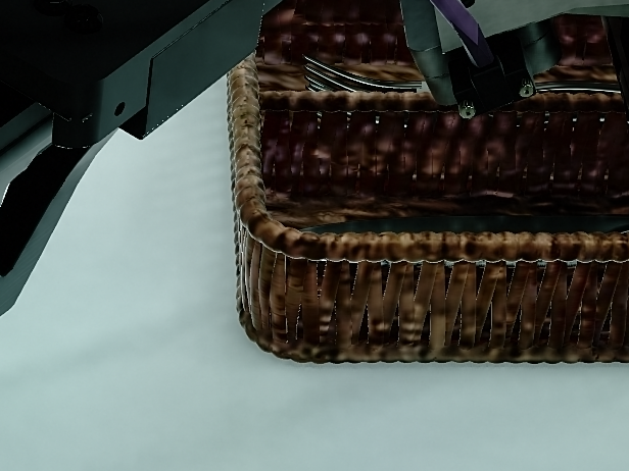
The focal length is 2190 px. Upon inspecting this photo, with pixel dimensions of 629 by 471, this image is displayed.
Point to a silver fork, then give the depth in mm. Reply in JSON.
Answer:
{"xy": [389, 86], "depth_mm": 786}

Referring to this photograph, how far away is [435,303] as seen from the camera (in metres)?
0.667

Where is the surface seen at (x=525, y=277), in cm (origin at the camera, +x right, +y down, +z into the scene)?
(6.4, 1.3, 66.3)

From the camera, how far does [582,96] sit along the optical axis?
72.1 centimetres

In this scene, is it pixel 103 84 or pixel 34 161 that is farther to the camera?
pixel 34 161

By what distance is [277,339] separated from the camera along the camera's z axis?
0.679 meters

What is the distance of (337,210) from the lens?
28.91 inches

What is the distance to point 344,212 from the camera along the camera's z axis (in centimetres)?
73.4

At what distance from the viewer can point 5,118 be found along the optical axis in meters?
0.344

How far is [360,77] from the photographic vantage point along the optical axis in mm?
785

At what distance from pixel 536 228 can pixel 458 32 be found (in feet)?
0.347

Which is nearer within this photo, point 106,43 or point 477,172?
point 106,43

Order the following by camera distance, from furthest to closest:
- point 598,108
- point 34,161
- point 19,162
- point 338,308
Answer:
point 598,108, point 338,308, point 34,161, point 19,162

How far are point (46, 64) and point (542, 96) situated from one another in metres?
0.413

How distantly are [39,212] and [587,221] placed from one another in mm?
330

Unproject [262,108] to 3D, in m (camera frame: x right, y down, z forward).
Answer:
(-0.017, -0.041, 0.713)

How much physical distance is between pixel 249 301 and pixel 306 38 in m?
0.144

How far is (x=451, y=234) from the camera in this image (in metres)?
0.653
